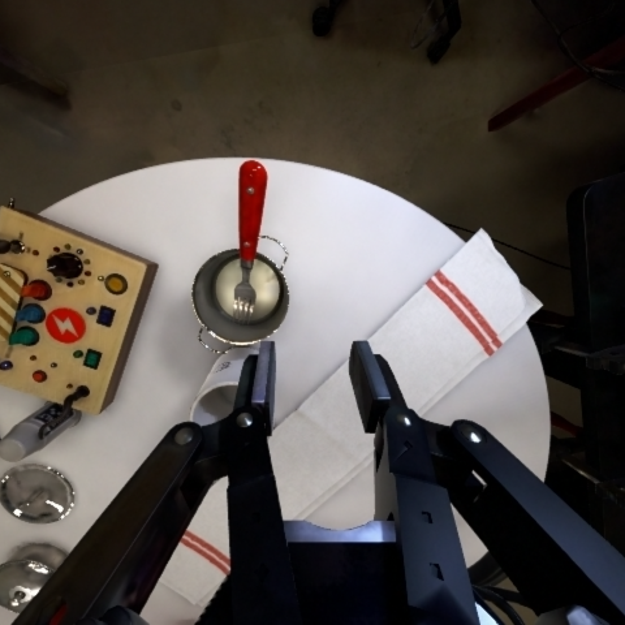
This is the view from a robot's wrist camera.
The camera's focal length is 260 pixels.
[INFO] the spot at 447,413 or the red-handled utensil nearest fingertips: The red-handled utensil.
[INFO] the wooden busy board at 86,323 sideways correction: Left by 236 millimeters.
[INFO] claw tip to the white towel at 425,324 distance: 266 millimeters.
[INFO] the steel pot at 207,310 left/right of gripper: Left.
